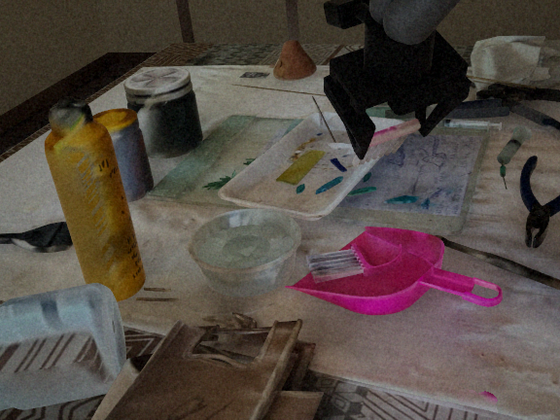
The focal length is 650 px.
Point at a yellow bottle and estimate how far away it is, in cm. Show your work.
Pixel: (111, 252)
Opposite edges: (63, 212), (126, 195)
Size in the image = sqrt((126 - 63)**2 + (212 - 195)**2) = 65 px
Physical size ~ 6.2 cm
Depth = focal length * physical size / size in the image = 650 * 6.2 / 65 = 62.0 cm
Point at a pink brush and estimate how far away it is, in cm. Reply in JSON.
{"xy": [345, 263], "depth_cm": 65.9}
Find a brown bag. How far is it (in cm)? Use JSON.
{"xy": [217, 396], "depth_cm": 49.1}
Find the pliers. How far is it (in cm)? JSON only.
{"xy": [481, 107], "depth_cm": 95.4}
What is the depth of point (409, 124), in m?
0.633
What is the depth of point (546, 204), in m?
0.698
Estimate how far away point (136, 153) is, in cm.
83.0
